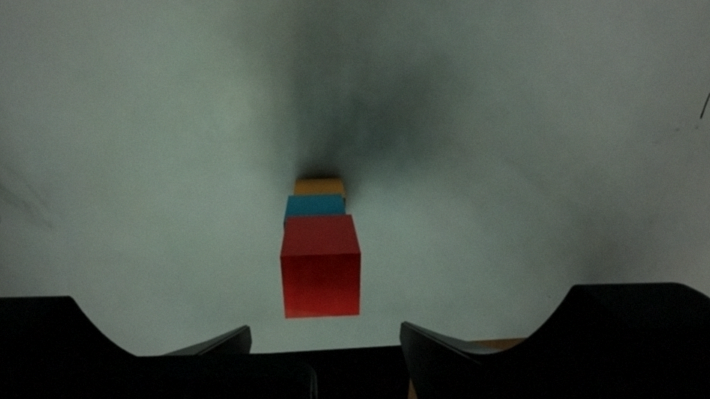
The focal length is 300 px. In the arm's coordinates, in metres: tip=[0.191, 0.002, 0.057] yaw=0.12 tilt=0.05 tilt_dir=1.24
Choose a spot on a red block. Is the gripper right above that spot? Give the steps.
Red block: pixel (334, 271)
Where the gripper would land: (324, 311)
Offset right in the picture ≈ 0.005 m
Offset up in the picture ≈ 0.026 m
Picture right, in the arm's axes = (cos(yaw), sin(yaw)) = (cos(0.12), sin(0.12)) = (0.993, 0.120)
Picture up, in the arm's axes = (-sin(yaw), cos(yaw)) = (-0.120, 0.993)
Move = offset right · picture right + offset up · picture up = 0.005 · (0.993, 0.120) + 0.026 · (-0.120, 0.993) = (0.002, 0.026) m
Target = tip + move = (0.191, 0.002) + (0.002, 0.026) = (0.193, 0.028) m
Length of the move = √(0.002² + 0.026²) = 0.026 m
Lined up (within 0.02 m)? 0.026 ≥ 0.02, so no
